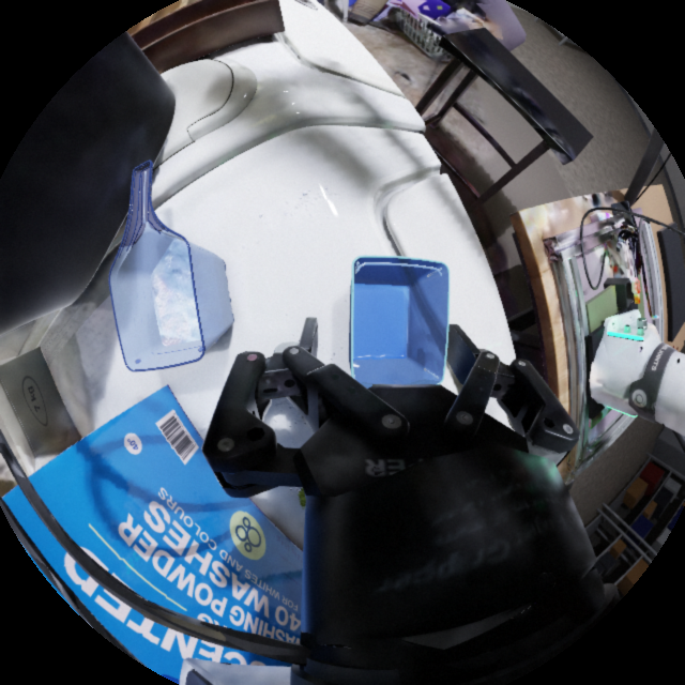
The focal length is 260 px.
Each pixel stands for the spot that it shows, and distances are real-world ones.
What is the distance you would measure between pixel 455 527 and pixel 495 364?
9.9 cm

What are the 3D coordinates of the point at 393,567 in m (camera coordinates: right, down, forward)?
(0.009, 0.038, 0.032)

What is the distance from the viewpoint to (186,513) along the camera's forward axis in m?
0.135

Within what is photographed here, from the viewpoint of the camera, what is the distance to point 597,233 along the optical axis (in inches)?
11.02

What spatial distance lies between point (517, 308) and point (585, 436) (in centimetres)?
91.5

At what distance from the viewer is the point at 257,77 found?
0.450 feet

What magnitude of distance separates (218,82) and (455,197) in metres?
0.268

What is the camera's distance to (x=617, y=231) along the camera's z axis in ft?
0.875

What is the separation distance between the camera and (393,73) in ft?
2.782

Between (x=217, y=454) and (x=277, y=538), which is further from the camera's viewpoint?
(x=277, y=538)

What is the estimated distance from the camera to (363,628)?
0.079ft

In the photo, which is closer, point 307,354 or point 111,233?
point 307,354

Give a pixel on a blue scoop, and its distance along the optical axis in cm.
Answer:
(161, 280), 15.1 cm

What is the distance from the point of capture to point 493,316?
253 millimetres

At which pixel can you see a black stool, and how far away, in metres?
(562, 145), 0.341 metres

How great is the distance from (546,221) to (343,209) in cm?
36.0

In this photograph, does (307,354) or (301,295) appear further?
(301,295)

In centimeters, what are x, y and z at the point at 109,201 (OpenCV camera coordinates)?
(-17.9, -10.9, 12.3)

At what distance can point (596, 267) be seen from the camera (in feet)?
1.007
